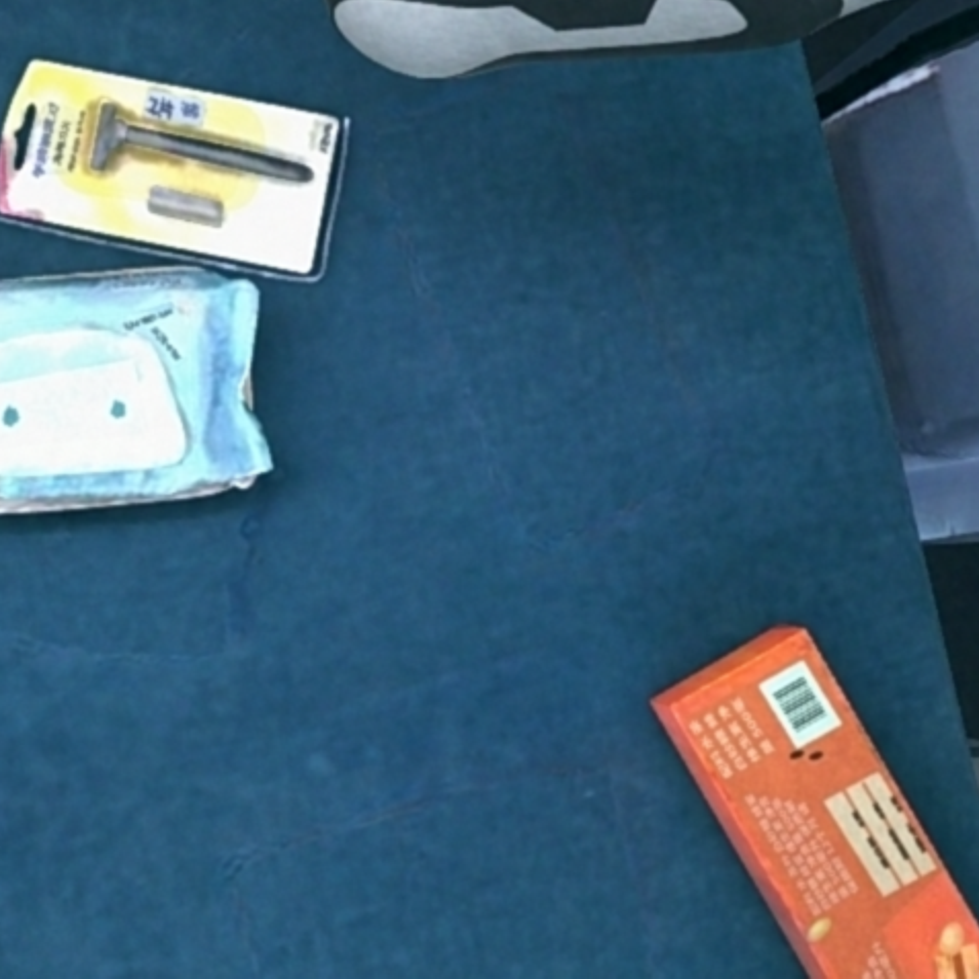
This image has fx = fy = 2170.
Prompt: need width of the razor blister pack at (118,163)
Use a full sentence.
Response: The span of the razor blister pack at (118,163) from edge to edge is 9 centimetres.

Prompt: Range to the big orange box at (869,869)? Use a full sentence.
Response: From the viewpoint of this photo, the big orange box at (869,869) is 118 centimetres away.

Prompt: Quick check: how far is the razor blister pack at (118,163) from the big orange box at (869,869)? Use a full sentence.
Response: From the razor blister pack at (118,163) to the big orange box at (869,869) it is 57 centimetres.

